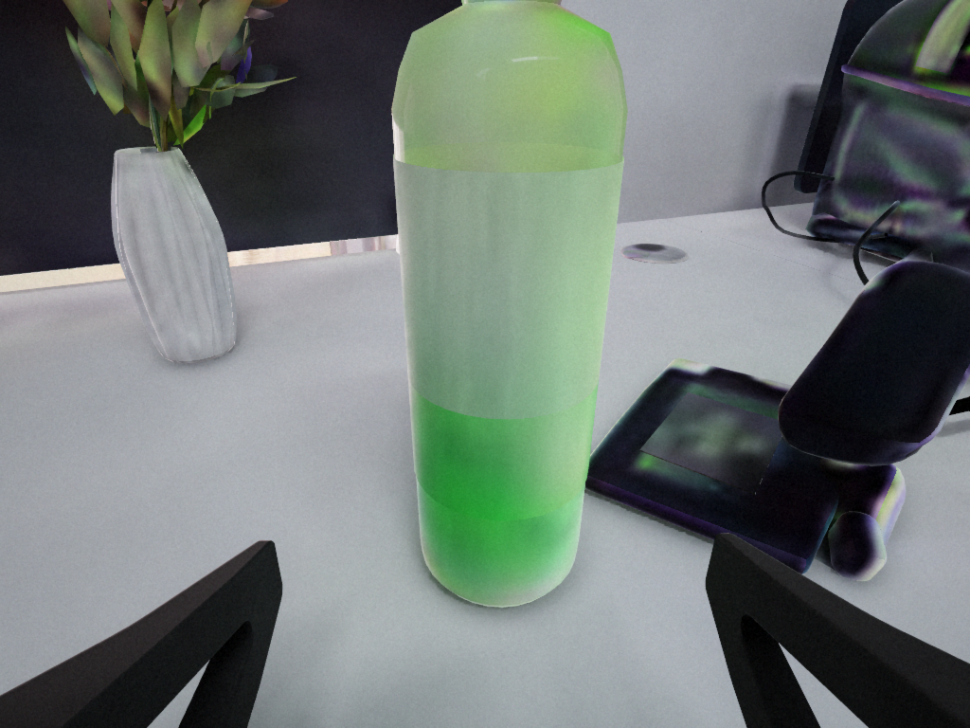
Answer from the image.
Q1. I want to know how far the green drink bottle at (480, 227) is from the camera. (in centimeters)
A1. 13.1 cm

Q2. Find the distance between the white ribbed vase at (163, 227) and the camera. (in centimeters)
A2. 32.0 cm

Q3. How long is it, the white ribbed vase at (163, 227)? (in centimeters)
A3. 13.1 cm

